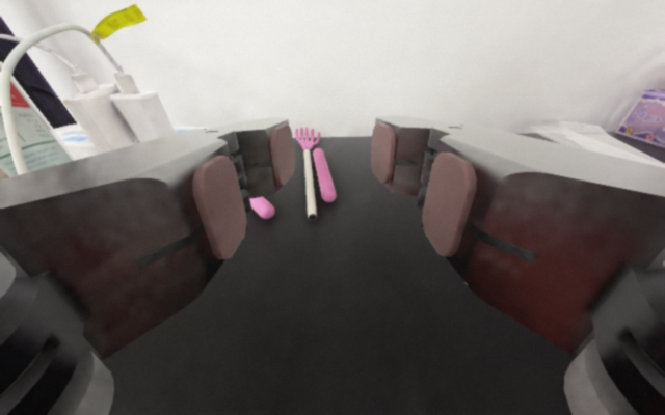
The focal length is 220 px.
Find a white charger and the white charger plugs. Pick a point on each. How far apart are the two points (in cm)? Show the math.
White charger: at (98, 113), depth ≈ 22.0 cm
White charger plugs: at (153, 118), depth ≈ 23.6 cm
Gap across the image ≈ 4.2 cm
Depth gap = 23.6 − 22.0 = 1.6 cm
Total distance = √(gap across the image² + depth gap²) = √(4.2² + 1.6²) = 4.5 cm
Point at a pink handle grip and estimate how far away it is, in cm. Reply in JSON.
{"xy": [319, 160], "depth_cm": 25.7}
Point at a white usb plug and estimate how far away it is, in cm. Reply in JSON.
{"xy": [87, 85], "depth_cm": 21.5}
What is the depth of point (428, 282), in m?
0.142
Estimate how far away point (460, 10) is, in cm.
28.3
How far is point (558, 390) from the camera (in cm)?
9.8
